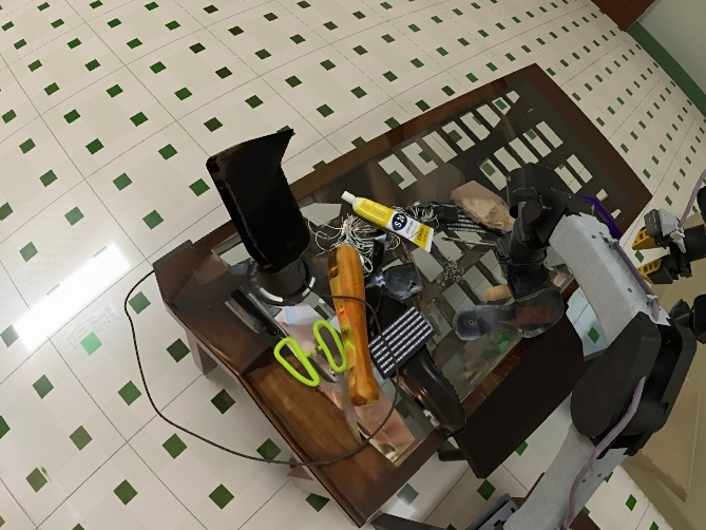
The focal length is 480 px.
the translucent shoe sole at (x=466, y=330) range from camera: 0.745 m
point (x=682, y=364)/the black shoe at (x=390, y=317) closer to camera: point (x=682, y=364)
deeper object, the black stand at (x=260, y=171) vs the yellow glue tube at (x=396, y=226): the yellow glue tube
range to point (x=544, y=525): 0.452 m
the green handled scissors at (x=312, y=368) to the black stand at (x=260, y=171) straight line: 0.284 m
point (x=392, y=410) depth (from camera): 0.653 m
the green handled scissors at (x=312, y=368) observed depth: 0.657 m
